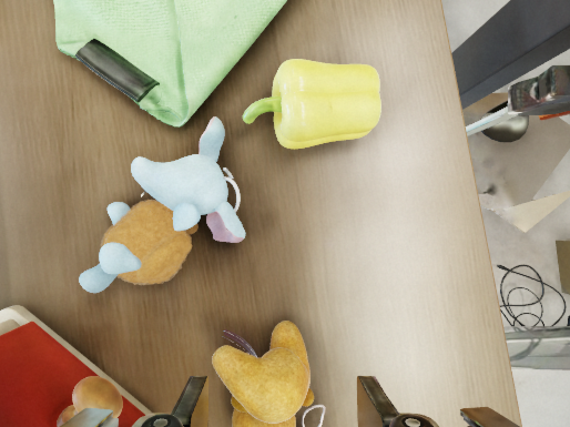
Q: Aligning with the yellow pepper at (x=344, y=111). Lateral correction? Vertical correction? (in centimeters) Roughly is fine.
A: Right 3 cm / up 13 cm.
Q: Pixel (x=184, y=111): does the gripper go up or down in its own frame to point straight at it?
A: Up.
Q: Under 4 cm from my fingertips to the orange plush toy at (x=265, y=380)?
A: Yes.
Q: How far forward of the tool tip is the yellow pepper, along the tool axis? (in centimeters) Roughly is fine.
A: Roughly 3 cm.
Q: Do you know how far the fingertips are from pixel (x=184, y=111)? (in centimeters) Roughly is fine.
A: Roughly 16 cm.
